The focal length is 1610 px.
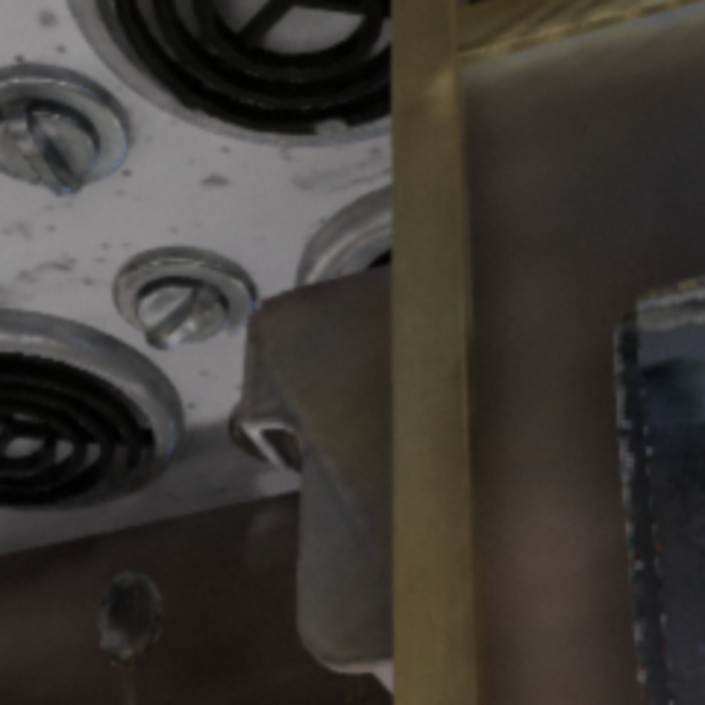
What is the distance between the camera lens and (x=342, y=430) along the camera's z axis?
258 mm

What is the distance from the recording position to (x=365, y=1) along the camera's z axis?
479mm

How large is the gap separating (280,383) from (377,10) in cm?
23.9

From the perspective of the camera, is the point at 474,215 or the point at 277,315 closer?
the point at 474,215

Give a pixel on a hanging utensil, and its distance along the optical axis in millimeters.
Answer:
(136, 597), 661 millimeters

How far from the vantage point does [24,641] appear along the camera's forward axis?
0.750 metres

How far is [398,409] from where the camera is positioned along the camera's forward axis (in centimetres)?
23.5

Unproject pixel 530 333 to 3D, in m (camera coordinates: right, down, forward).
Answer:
(0.026, -0.003, 0.239)

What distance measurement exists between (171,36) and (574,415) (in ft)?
0.972

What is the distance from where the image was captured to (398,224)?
25.6 centimetres

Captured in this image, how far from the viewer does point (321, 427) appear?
26.0cm

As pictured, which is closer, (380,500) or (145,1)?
(380,500)

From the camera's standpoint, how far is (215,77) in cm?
50.5

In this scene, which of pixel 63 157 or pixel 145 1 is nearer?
pixel 145 1

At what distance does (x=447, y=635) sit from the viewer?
0.690 feet

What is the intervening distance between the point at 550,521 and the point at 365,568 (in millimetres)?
34

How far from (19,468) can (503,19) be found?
45.9cm

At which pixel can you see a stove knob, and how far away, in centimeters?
[48,142], 53.7 centimeters

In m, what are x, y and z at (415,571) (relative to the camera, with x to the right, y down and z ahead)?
(0.009, 0.030, 0.218)
